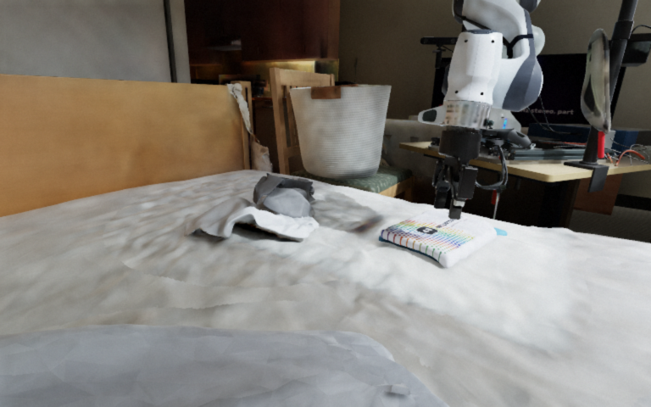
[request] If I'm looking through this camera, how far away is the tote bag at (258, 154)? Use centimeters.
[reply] Approx. 149.7cm.
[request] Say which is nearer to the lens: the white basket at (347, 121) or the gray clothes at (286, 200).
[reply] The gray clothes.
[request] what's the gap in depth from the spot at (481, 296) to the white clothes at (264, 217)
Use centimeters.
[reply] Approx. 16.0cm.
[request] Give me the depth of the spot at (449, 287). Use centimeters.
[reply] Approx. 62.2cm.
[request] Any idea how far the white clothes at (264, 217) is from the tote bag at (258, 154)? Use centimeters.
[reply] Approx. 79.6cm.
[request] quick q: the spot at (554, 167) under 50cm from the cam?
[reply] No.
